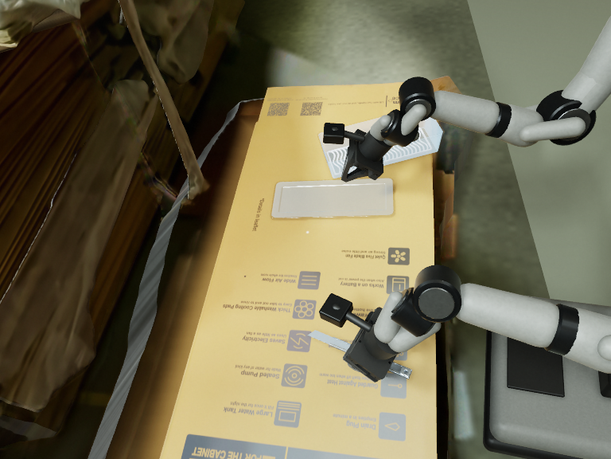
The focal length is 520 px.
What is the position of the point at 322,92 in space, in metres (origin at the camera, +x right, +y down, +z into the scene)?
(0.048, -0.393, 1.479)

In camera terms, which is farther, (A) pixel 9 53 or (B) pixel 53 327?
(B) pixel 53 327

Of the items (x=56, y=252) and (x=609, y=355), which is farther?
(x=56, y=252)

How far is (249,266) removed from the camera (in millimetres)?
1136

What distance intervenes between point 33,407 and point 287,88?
1204 millimetres

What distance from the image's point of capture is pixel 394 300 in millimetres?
756

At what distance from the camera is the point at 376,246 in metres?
1.124

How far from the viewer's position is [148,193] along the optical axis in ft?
8.034

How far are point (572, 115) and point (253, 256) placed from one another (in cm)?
68.6

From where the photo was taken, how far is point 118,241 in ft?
7.076

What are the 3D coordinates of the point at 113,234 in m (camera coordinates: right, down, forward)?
(-0.797, 0.021, 2.111)

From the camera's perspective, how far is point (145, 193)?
7.949 feet

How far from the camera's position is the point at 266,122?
4.699 feet

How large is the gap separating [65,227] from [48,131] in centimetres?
32.3

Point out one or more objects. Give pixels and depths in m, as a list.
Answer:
- clear plastic tray lid (286, 201): 1.236 m

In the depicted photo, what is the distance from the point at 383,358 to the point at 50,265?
120.9 cm

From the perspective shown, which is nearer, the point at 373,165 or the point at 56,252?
the point at 373,165

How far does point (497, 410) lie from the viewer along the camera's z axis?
4.834 ft
